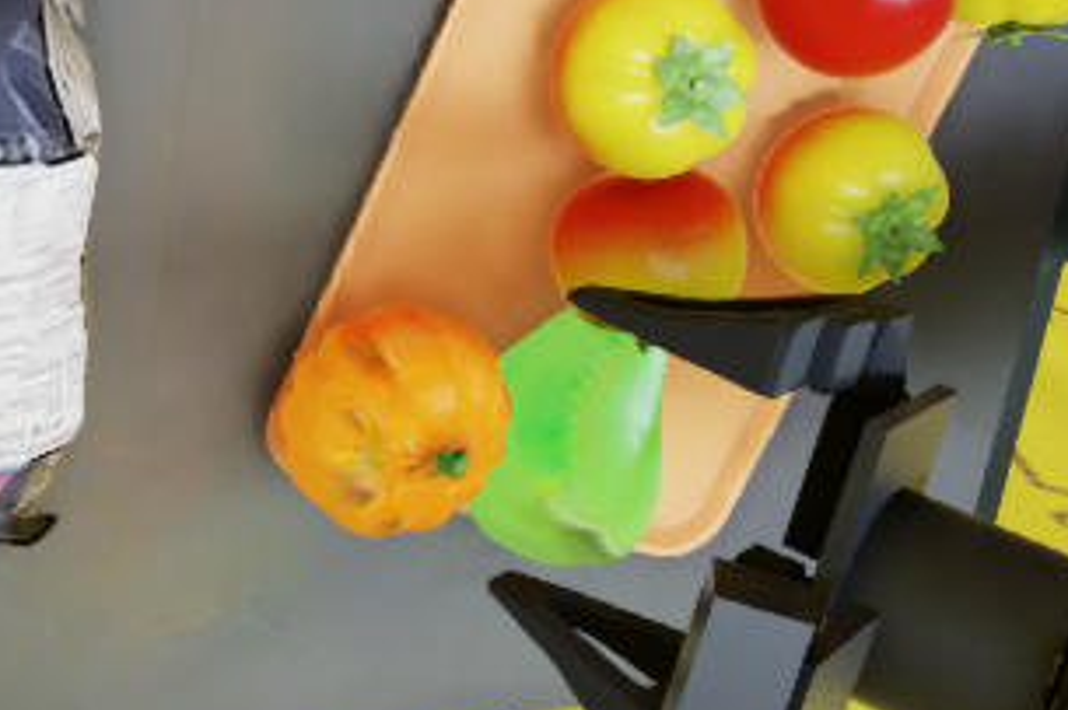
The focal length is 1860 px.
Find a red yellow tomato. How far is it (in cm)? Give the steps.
Pixel: (852, 169)
Edge pixels: (763, 243), (934, 158)
Size in pixels = √((934 − 763)² + (243 − 158)²) = 191 px
True size ≈ 7.0 cm
Depth = focal length × true size / size in pixels = 1860 × 7.0 / 191 = 68.2 cm
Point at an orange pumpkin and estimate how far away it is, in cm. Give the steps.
Pixel: (414, 428)
Edge pixels: (320, 506), (475, 332)
Size in pixels = √((475 − 320)² + (506 − 332)²) = 233 px
True size ≈ 8.3 cm
Depth = focal length × true size / size in pixels = 1860 × 8.3 / 233 = 66.3 cm
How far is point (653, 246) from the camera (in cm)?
65.1
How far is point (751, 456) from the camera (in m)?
0.782
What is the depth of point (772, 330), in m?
0.462
